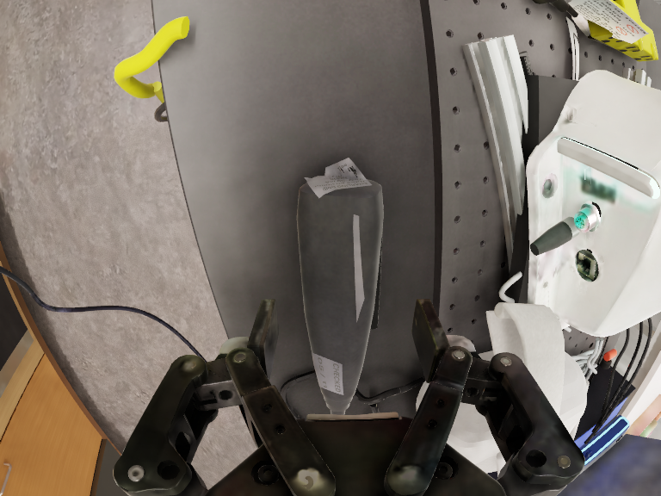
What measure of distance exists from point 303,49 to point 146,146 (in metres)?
0.813

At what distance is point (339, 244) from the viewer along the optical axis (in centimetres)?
17.7

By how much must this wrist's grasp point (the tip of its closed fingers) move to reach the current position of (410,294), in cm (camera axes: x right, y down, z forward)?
(5.5, 0.5, 8.8)

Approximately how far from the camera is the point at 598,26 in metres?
0.165

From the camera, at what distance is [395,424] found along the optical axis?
0.095m

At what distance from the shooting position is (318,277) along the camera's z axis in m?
0.190

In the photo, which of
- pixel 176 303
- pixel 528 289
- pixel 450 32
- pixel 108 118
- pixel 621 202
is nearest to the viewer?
pixel 621 202

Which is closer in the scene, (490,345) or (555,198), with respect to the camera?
(555,198)

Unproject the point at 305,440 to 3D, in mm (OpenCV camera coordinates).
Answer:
(-7, 53, 83)

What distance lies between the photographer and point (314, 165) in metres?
0.200

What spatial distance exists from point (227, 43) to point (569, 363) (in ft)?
1.243

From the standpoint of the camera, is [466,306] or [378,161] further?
[466,306]

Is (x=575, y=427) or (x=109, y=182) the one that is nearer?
(x=575, y=427)

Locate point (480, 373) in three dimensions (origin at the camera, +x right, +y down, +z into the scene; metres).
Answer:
(0.057, 0.048, 0.115)

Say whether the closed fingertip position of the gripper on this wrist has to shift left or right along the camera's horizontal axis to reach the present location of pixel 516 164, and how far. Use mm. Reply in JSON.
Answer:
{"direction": "right", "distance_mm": 112}

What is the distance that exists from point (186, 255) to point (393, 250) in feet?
2.830

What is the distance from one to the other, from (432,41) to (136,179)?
0.892m

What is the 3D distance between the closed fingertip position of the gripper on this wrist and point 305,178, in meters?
0.077

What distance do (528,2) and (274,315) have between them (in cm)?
27.3

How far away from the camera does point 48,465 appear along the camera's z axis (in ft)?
2.071

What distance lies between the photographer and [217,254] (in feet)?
0.675

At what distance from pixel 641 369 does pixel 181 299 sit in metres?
1.472

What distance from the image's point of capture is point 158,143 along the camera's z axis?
809 mm

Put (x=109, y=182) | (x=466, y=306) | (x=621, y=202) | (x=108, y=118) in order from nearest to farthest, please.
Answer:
1. (x=621, y=202)
2. (x=466, y=306)
3. (x=108, y=118)
4. (x=109, y=182)

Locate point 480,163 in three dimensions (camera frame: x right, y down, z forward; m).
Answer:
(0.104, -0.059, 0.216)

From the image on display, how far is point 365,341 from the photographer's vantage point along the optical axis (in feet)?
0.699

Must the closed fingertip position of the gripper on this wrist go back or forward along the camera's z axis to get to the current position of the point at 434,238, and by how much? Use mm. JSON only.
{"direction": "forward", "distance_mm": 73}
